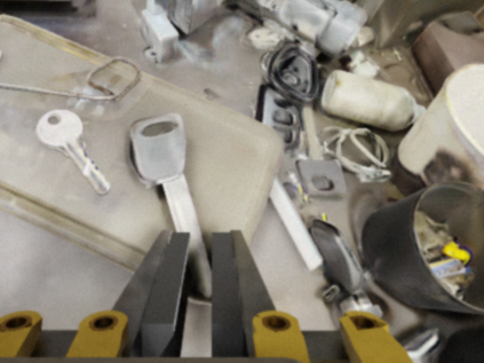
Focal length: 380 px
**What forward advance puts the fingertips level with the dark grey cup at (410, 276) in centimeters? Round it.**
Around 4 centimetres to go.

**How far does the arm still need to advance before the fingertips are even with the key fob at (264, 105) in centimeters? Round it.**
Approximately 12 centimetres.

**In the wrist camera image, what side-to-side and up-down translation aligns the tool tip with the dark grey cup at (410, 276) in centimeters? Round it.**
Go 11 centimetres right and 3 centimetres down.

